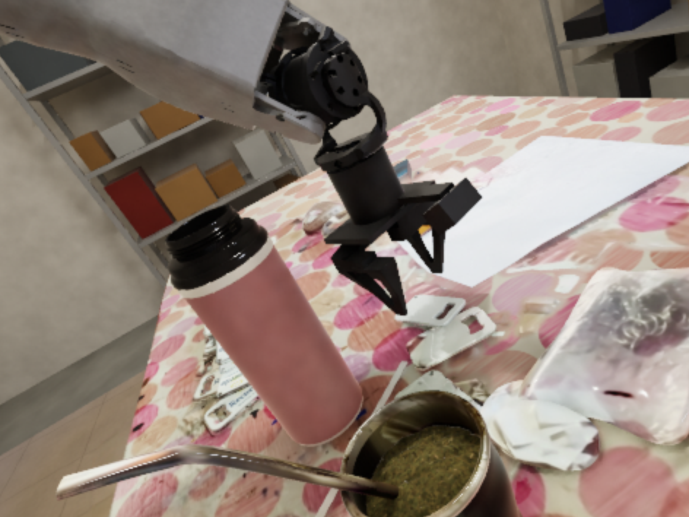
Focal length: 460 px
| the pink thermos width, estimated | 0.07 meters. |
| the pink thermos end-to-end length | 0.21 meters. |
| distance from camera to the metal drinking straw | 0.19 meters. |
